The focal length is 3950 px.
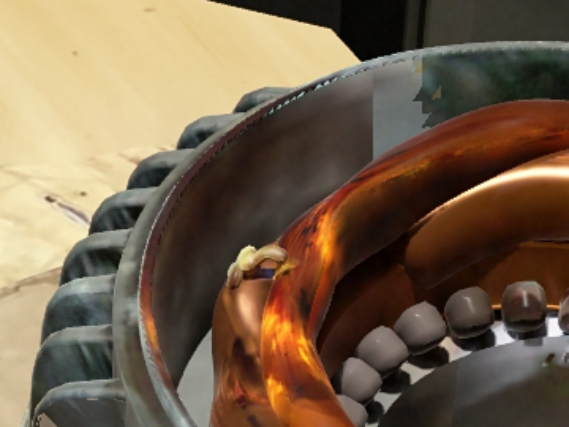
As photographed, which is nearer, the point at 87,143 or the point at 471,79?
the point at 471,79

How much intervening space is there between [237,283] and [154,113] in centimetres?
22.9

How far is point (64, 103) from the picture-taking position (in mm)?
837

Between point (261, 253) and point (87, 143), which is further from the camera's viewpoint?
point (87, 143)

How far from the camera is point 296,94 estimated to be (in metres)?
0.64

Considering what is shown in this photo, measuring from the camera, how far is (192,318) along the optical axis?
0.63 meters

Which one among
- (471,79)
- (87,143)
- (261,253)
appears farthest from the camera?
(87,143)

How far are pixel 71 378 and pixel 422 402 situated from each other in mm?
66

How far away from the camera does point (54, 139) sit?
0.83m

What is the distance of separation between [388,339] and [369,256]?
0.046ft

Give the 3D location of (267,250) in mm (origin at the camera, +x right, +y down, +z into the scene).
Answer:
(-3, 6, 609)

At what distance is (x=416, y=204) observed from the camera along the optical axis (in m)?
0.63

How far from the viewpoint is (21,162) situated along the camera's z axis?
82.3cm

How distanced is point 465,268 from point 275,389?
0.209 feet

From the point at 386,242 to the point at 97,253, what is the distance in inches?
1.84

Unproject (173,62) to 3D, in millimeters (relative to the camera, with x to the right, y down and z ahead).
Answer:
(-24, -32, 849)

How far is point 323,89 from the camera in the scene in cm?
64.1

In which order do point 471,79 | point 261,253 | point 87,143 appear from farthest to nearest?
point 87,143 → point 471,79 → point 261,253

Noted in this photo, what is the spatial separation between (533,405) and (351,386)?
4.4 cm

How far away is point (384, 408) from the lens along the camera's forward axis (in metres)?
0.63

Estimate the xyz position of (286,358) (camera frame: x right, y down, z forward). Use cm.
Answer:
(0.0, 2.2, 59.1)

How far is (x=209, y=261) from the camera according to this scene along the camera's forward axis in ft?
2.09
